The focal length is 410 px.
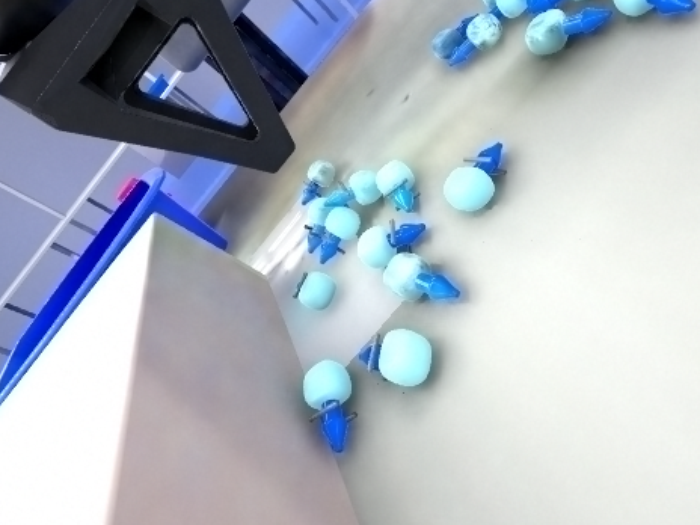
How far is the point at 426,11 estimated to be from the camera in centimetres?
21.5

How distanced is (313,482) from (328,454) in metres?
0.013

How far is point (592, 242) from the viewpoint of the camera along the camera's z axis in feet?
0.299

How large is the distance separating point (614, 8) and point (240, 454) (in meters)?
0.157

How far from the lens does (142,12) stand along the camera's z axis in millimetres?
109

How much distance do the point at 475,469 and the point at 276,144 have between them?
0.121 metres

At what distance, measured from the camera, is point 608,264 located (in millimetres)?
87

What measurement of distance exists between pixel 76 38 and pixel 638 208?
14.5 centimetres

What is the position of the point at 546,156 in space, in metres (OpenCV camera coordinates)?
(0.053, -0.030, 0.110)

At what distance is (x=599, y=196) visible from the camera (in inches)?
3.71

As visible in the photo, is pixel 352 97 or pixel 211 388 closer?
pixel 211 388

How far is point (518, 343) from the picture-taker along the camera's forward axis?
9.3 cm

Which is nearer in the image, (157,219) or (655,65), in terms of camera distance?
(655,65)

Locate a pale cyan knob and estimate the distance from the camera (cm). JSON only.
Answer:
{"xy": [409, 356], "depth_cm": 9.9}

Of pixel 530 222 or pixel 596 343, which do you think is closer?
pixel 596 343

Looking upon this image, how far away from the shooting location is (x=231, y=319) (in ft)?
0.426

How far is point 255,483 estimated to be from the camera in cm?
8.5

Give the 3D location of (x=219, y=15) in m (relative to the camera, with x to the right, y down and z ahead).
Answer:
(-0.041, -0.077, 0.116)
